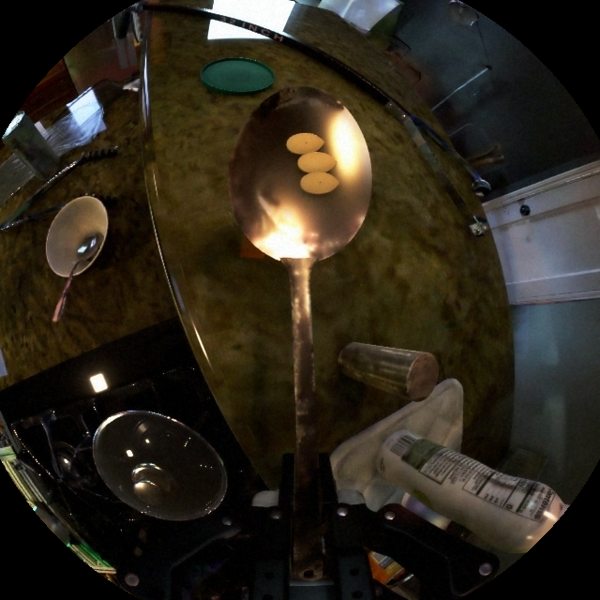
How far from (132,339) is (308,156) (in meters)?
0.32

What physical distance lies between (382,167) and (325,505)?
0.966 ft

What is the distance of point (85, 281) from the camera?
0.25m

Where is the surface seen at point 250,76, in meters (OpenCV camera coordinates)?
(-0.056, -0.257, 0.177)

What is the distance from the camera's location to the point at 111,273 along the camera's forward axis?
0.27 m

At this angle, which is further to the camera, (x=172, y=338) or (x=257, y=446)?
(x=172, y=338)

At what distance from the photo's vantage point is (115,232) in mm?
270

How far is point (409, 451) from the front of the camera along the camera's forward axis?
156mm

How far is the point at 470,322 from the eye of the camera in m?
0.26

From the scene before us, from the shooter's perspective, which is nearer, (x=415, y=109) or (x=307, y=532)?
(x=307, y=532)

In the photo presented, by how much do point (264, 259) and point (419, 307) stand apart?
0.16 meters

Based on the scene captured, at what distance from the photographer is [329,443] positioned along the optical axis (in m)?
0.18

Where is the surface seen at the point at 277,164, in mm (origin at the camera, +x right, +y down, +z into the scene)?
(-12, -71, 108)

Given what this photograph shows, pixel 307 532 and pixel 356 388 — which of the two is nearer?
pixel 307 532

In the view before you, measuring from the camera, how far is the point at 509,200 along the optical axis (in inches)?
36.04

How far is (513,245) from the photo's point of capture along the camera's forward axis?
101.3 centimetres
